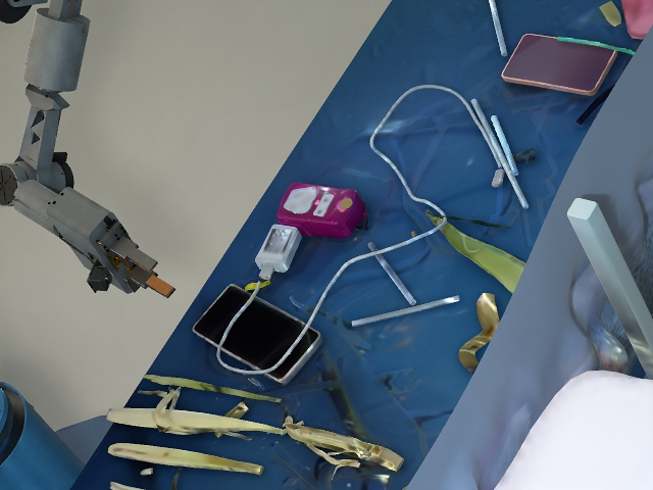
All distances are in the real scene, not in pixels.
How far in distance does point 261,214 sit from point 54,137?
1.096ft

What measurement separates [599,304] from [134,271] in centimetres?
73.2

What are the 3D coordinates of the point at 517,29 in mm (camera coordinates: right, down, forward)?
(241, -271, 2848)

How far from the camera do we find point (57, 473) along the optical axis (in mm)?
2914

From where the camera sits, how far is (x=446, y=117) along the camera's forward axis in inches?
110.35

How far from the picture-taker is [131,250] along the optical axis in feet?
9.20

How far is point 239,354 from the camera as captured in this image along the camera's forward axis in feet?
8.80

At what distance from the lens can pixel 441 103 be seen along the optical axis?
2821 millimetres

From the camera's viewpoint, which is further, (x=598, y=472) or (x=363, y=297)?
(x=363, y=297)

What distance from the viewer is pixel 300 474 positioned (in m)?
2.56

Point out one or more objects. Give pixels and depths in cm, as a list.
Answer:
- long green leaf (495, 265): 260.7 cm
- pale leaf strip (139, 454): 265.2 cm
- thin green leaf strip (204, 387): 268.3 cm
- phone (587, 76): 274.0 cm
- yellow-olive scrap (607, 7): 280.8 cm
- split pale leaf stalk (317, 440): 255.0 cm

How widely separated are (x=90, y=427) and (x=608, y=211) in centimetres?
122.1

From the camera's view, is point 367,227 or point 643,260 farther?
point 367,227

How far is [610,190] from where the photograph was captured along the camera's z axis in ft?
7.63

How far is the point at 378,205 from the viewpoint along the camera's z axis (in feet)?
9.05

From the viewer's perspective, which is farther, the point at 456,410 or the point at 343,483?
the point at 343,483

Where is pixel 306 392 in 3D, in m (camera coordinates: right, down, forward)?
(-0.023, 0.171, 2.625)

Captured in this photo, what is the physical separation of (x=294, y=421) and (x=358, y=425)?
83mm
